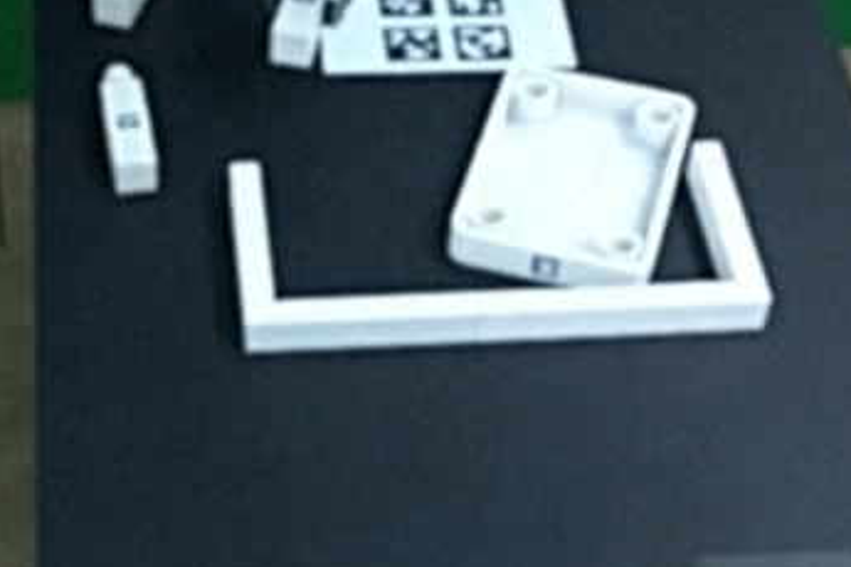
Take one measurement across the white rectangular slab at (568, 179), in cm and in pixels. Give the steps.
True size ≈ 15.2 cm
Endpoints: (476, 158), (668, 202)
Size in the image = √((668 − 476)² + (202 − 158)²) = 197 px
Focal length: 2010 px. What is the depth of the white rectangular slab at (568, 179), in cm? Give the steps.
Depth = focal length × true size / size in the image = 2010 × 15.2 / 197 = 155.1 cm
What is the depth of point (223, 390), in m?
1.456
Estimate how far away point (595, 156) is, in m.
1.610
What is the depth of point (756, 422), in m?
1.444
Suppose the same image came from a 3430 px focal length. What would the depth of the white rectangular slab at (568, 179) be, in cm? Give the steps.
Depth = focal length × true size / size in the image = 3430 × 15.2 / 197 = 264.6 cm
